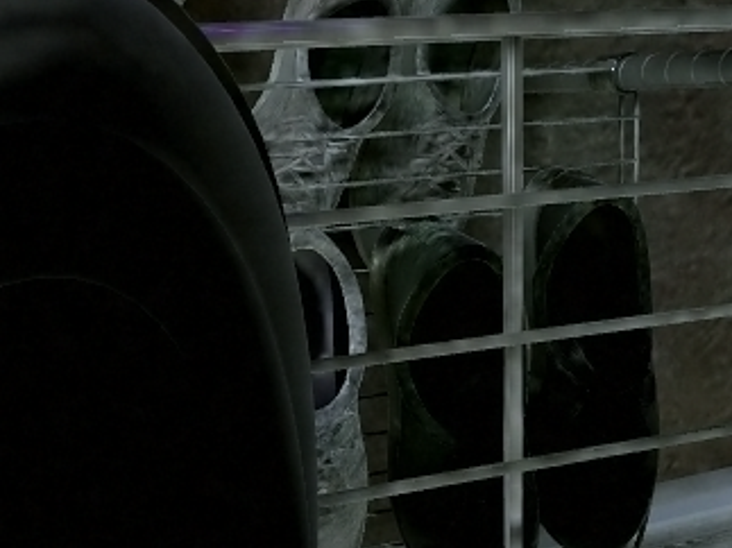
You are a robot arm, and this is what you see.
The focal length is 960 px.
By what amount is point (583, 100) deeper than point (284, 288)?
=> 75.7 centimetres
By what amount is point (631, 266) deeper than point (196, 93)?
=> 58.2 centimetres
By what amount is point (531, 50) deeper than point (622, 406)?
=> 20.6 centimetres
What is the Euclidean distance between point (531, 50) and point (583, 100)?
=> 6.7 centimetres
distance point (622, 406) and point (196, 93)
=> 57.9 centimetres
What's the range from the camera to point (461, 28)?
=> 19.2 centimetres
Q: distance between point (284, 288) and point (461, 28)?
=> 10.2 centimetres
